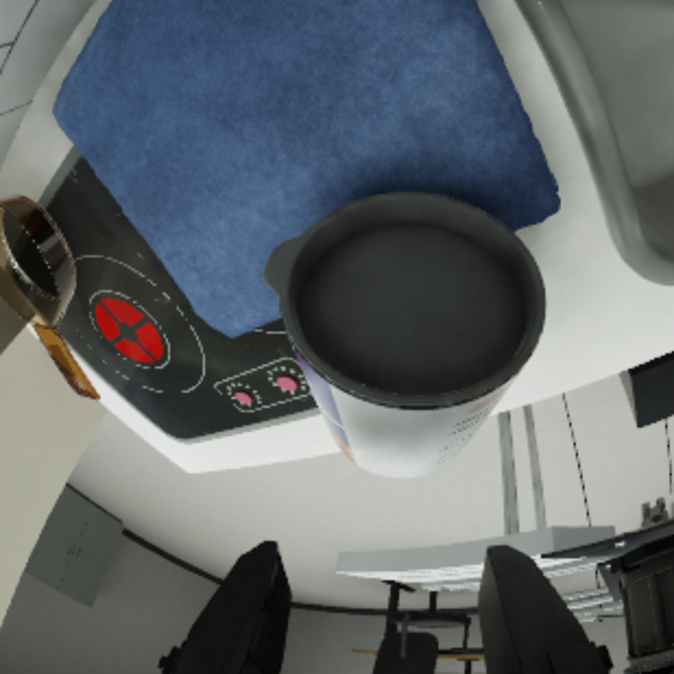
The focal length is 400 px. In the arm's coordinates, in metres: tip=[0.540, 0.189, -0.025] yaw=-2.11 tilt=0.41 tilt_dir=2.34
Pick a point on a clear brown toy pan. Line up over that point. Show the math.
Clear brown toy pan: pixel (38, 269)
Where the gripper would land: (398, 464)
Gap right in the picture ≈ -0.227 m
Gap up in the picture ≈ 0.018 m
Picture right, in the arm's axes = (cos(yaw), sin(yaw)) = (cos(-2.11), sin(-2.11)) = (-0.513, -0.858)
Picture up, in the arm's axes = (-sin(yaw), cos(yaw)) = (0.858, -0.513)
Move = gap right * picture right + gap up * picture up = -0.227 * (-0.513, -0.858) + 0.018 * (0.858, -0.513) = (0.132, 0.186) m
New position = tip + move = (0.540, 0.189) + (0.132, 0.186) = (0.672, 0.375) m
Length of the move = sqrt(0.132^2 + 0.186^2) = 0.228 m
Lined up before the move (within 0.02 m)? 0.228 >= 0.02, so no
